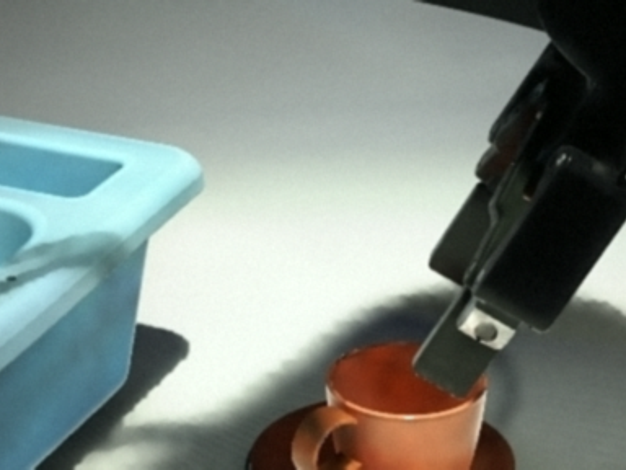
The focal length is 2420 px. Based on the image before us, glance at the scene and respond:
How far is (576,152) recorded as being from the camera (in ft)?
2.48

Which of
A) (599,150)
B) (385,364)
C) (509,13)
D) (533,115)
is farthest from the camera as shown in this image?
(509,13)

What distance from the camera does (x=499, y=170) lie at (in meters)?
0.87

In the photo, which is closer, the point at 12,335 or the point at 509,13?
the point at 12,335

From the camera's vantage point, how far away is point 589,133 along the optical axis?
2.559 ft

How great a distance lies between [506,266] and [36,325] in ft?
0.54

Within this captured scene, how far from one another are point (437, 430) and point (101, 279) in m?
0.13

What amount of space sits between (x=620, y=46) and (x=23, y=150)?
0.901 ft

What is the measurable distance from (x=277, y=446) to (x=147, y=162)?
119 millimetres

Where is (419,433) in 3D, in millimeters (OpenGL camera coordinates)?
(37, -70, -849)

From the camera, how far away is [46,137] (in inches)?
37.27

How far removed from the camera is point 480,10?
1741 mm

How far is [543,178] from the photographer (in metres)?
0.77

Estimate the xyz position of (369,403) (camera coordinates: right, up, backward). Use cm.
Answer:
(2.1, -6.3, -90.1)

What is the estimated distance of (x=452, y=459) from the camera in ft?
2.83

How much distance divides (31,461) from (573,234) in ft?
0.79

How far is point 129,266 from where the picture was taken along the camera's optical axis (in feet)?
3.02

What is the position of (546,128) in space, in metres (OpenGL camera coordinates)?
(0.078, 0.035, -0.801)

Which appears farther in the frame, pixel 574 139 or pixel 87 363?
pixel 87 363

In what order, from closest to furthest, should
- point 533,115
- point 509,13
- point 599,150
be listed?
point 599,150
point 533,115
point 509,13

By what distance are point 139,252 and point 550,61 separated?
6.92 inches

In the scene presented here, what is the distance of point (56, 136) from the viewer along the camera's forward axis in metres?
0.95

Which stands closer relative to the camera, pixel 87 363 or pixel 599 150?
pixel 599 150
